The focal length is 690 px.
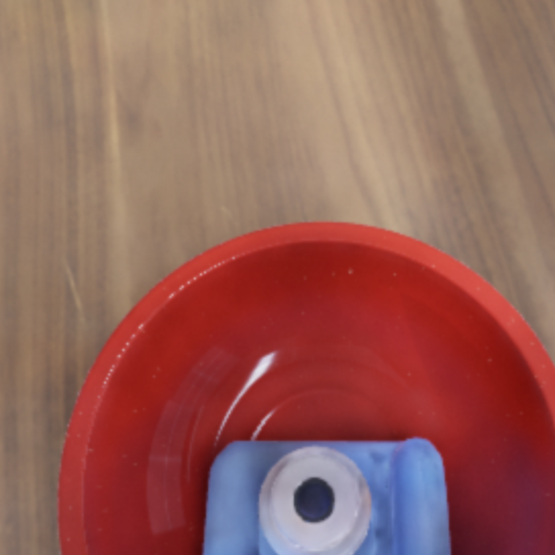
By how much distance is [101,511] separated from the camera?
22.8cm

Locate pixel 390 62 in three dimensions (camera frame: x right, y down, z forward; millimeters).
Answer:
(55, -104, 321)

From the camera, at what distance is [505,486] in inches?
9.51

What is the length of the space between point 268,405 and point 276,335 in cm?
2.7

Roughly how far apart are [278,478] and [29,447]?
0.114 meters

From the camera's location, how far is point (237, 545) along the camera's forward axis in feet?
0.787

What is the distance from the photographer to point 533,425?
0.743 feet

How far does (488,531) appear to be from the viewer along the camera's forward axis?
24.2 centimetres

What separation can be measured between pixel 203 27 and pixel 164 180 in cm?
8.5

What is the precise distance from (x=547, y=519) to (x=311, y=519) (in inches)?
2.88

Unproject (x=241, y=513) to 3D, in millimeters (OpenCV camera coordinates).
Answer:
(-12, 79, 244)

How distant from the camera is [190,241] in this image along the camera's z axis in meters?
0.302

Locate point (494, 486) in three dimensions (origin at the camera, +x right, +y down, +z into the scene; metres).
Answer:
(0.077, 0.073, 0.246)

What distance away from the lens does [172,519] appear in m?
0.257

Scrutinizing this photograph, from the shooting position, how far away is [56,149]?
321 mm

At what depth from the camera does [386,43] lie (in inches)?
12.78
